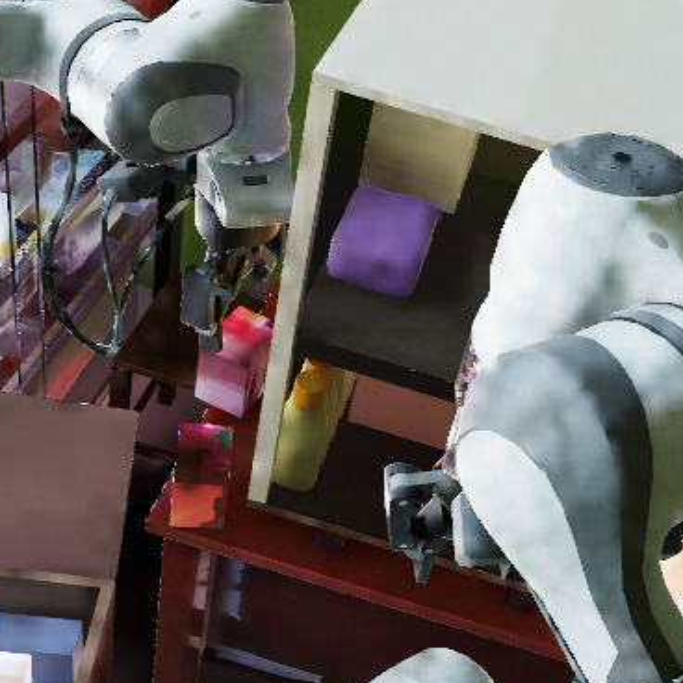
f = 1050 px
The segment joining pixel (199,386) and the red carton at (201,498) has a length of 162 millimeters.
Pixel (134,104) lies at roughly 773 millimeters from the camera.
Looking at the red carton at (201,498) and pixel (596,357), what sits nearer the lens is pixel (596,357).
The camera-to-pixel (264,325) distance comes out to 1062 millimeters.
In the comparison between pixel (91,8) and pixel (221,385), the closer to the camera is pixel (91,8).
